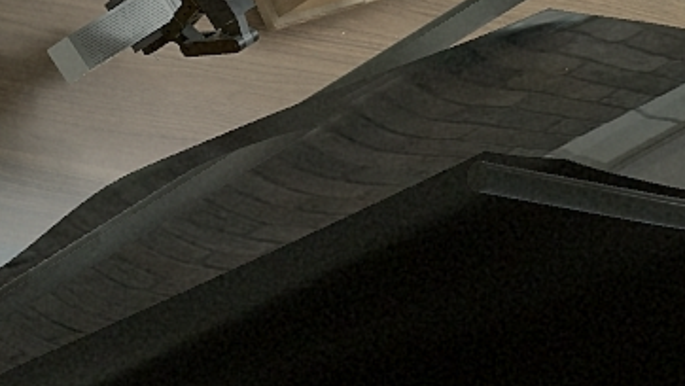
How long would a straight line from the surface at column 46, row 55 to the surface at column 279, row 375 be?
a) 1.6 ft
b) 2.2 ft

b

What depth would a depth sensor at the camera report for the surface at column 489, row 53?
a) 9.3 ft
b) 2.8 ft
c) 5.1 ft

a

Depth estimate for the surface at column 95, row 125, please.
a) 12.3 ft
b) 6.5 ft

a

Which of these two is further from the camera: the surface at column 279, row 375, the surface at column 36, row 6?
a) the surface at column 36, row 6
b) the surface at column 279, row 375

a

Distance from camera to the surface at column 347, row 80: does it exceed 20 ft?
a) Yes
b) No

b

